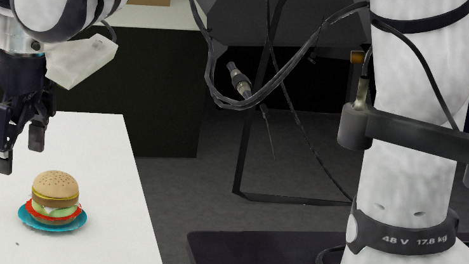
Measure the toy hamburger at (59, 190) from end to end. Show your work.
True size ≈ 7.9 cm
Edge pixels: (47, 224), (66, 172)
Size in the image = √((66 - 47)² + (224 - 172)²) = 55 px
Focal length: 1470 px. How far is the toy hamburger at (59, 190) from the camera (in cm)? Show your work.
Distance = focal length · true size / size in the image = 1470 · 7.9 / 55 = 211.1 cm
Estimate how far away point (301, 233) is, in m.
2.133
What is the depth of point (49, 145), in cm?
235.8
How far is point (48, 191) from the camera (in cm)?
207.7
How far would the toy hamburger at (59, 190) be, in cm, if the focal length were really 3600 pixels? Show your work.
Distance = focal length · true size / size in the image = 3600 · 7.9 / 55 = 517.1 cm
